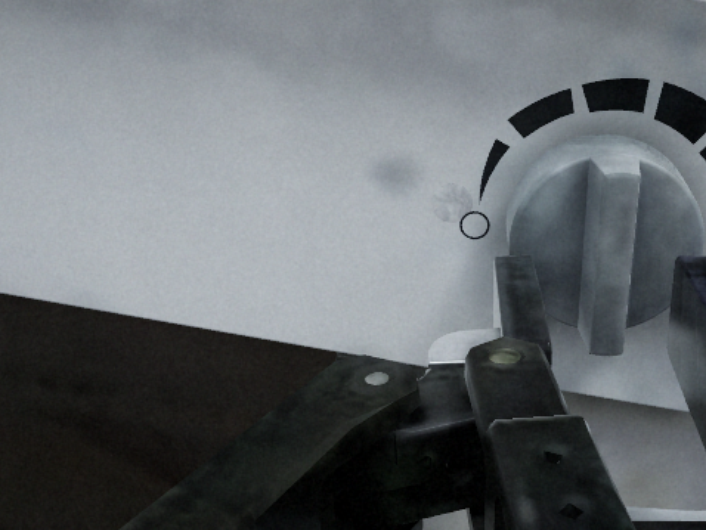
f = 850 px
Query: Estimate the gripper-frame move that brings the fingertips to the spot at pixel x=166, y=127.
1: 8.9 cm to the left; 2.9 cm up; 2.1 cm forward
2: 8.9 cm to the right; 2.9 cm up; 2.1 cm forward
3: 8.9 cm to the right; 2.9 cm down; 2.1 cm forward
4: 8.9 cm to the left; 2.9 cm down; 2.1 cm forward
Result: 1
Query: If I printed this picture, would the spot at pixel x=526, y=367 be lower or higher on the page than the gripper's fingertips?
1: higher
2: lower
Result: 2
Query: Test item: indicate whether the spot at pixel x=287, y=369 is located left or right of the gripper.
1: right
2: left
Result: 2
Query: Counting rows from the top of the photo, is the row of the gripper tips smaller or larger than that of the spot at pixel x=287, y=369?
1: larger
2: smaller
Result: 2
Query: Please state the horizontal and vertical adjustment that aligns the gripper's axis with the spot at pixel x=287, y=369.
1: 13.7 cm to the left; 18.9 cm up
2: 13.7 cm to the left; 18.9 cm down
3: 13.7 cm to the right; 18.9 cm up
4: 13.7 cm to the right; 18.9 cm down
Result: 2
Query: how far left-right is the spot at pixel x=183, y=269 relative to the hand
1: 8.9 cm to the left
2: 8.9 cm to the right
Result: 1
